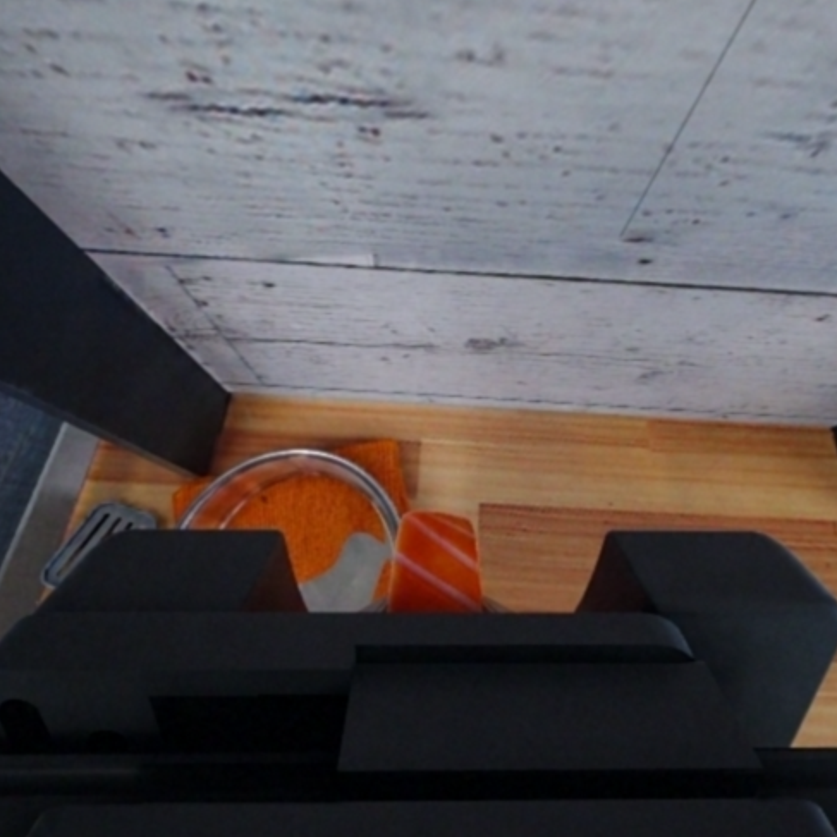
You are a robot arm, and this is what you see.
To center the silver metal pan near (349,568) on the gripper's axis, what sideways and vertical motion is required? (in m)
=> Left: 0.037 m, down: 0.034 m
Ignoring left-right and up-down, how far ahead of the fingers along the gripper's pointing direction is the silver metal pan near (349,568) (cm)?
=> 5.0 cm
